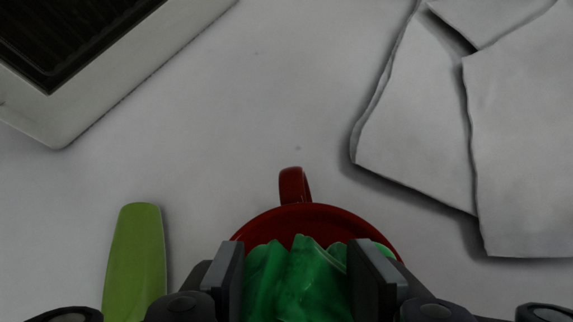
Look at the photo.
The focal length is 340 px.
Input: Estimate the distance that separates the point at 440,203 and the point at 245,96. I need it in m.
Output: They're about 0.175 m apart.
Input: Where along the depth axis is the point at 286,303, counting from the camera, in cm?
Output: Somewhere near 9.4 cm.
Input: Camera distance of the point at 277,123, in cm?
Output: Depth: 28.1 cm.
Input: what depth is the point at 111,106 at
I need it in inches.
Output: Estimated at 12.6 in.
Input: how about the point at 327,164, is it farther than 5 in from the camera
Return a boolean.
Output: true
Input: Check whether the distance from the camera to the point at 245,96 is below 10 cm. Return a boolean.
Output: false
